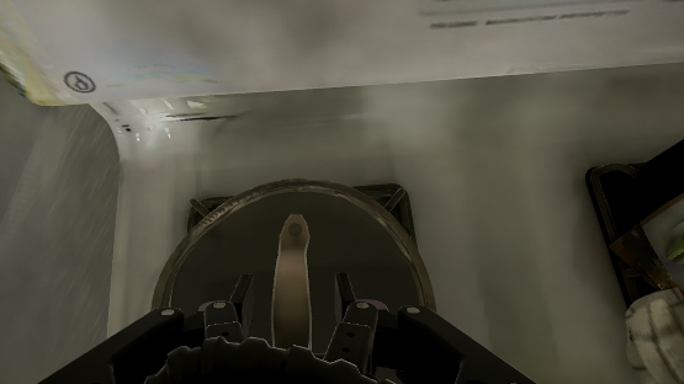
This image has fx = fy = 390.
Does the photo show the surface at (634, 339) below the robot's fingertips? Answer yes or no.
Yes
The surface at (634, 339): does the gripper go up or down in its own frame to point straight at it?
Down
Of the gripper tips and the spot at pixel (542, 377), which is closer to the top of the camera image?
The gripper tips
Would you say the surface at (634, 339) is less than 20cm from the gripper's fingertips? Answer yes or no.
No
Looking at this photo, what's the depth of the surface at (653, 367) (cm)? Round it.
Roughly 29cm
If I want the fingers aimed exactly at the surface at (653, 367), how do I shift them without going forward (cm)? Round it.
Right 27cm, then down 10cm
